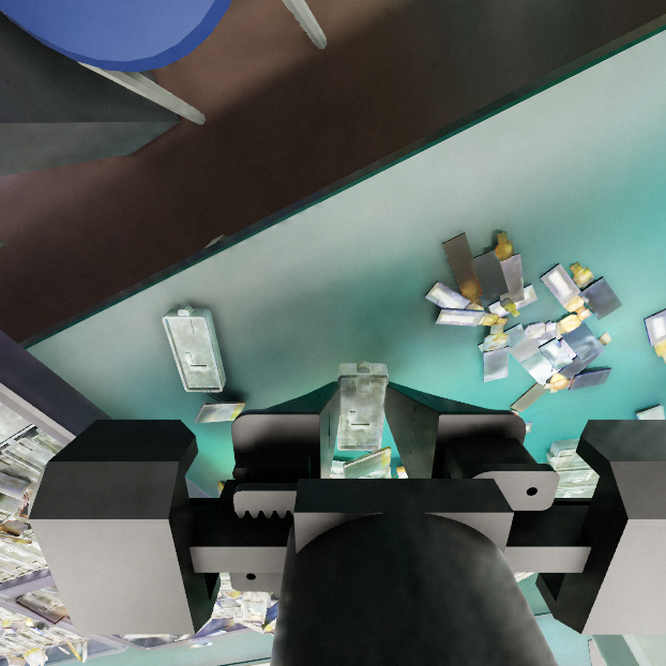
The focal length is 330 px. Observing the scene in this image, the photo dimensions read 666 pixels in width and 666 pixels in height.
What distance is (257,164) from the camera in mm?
749

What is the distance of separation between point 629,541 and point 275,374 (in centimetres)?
18.8

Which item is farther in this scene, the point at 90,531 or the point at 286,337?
the point at 286,337

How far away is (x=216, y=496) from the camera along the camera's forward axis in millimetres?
309

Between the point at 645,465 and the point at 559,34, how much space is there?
2.909 ft

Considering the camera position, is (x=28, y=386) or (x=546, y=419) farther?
(x=546, y=419)

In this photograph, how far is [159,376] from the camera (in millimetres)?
229

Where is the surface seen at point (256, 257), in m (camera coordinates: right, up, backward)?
(-0.042, 0.042, -0.183)

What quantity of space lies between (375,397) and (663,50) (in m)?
0.192

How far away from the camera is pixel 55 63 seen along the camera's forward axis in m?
0.421

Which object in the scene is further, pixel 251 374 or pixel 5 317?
pixel 5 317

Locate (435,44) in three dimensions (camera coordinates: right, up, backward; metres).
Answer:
(0.197, 0.555, -0.637)

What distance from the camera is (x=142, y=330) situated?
20.9 centimetres

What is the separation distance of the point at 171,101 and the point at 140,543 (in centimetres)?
66.1

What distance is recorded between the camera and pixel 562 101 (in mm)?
145

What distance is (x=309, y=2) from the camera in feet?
1.990

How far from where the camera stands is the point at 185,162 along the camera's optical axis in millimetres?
747
